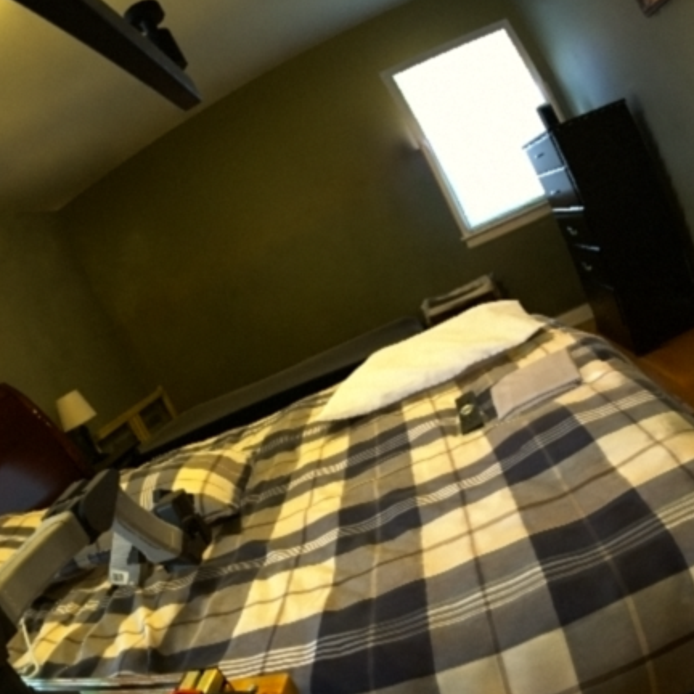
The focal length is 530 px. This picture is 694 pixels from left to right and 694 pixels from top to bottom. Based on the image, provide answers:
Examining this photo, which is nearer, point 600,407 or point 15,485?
point 600,407

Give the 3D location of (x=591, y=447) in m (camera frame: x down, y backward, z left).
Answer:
(0.145, -0.738, -0.375)

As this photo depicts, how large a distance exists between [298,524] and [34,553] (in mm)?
563

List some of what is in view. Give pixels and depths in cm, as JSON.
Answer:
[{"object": "white pillow", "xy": [412, 355], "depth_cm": 145.3}, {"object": "folded cloth", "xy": [559, 379], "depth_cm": 100.7}]

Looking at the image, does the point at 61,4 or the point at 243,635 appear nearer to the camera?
the point at 61,4

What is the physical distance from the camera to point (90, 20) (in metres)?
0.191

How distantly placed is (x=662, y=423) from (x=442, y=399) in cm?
64.2

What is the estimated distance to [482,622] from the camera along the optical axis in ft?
1.740

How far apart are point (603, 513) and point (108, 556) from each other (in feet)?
3.468

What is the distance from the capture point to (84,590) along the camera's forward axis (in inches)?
42.66

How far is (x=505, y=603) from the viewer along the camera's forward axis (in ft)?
1.770

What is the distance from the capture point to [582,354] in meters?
1.087

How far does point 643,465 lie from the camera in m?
0.637

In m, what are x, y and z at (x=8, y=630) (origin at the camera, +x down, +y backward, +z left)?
(0.311, -0.435, 0.362)

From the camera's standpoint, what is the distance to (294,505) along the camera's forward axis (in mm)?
1112

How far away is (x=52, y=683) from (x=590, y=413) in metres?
0.893

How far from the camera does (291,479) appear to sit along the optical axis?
1.258m

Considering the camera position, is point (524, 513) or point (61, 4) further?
point (524, 513)
